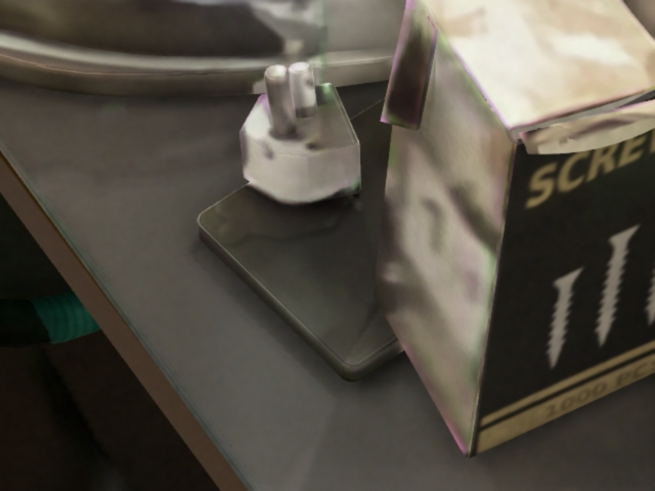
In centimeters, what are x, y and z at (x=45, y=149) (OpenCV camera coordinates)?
(-8.3, -2.8, 59.8)

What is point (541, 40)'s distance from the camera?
439 millimetres

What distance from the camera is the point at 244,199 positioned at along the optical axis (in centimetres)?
57.4

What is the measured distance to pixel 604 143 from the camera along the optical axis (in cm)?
42.5

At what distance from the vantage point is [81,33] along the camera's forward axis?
607mm

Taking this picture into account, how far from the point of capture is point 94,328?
1021 mm

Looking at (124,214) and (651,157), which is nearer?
(651,157)

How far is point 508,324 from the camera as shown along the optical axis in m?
0.481

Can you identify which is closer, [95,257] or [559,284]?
[559,284]

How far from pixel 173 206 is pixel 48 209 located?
3.6 centimetres

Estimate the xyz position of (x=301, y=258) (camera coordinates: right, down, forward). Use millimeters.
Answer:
(-7, 4, 560)

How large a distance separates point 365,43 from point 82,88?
0.086 m

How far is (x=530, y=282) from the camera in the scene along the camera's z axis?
47.2cm

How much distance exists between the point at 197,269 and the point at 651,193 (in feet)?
0.486

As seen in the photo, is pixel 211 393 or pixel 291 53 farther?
pixel 291 53

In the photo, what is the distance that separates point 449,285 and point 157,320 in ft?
0.336

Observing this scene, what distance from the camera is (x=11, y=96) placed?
2.009 ft
